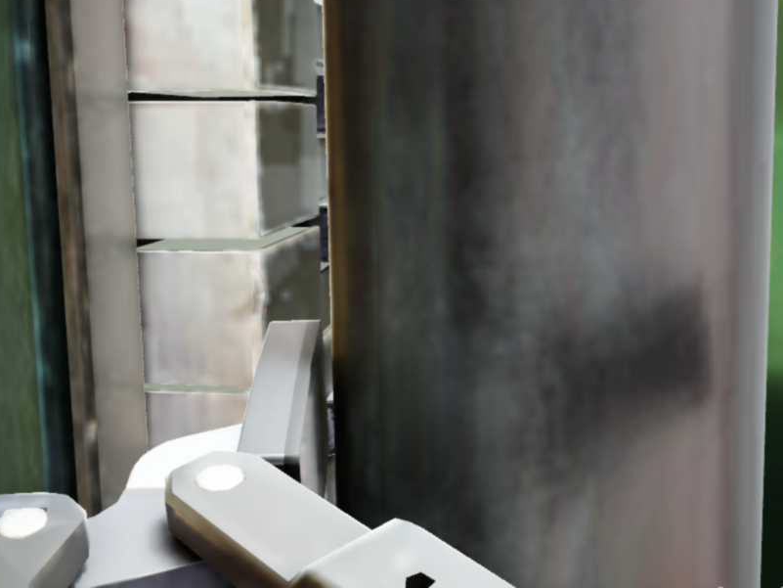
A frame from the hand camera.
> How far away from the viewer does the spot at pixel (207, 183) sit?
I'd estimate 0.178 m.
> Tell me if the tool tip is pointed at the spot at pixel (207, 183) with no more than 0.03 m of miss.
no
